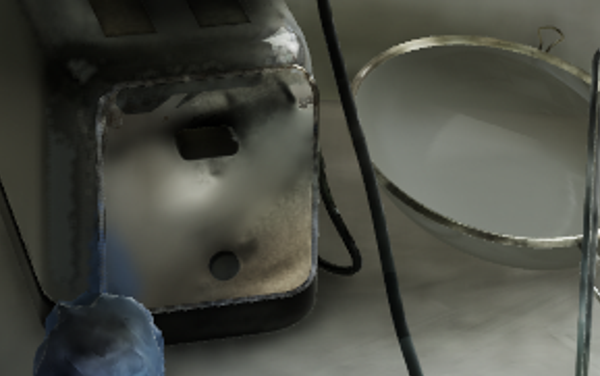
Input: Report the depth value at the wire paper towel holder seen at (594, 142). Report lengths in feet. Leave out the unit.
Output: 5.6
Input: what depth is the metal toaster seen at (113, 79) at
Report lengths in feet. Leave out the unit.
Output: 5.8
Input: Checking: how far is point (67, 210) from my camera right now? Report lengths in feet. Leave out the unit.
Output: 6.0
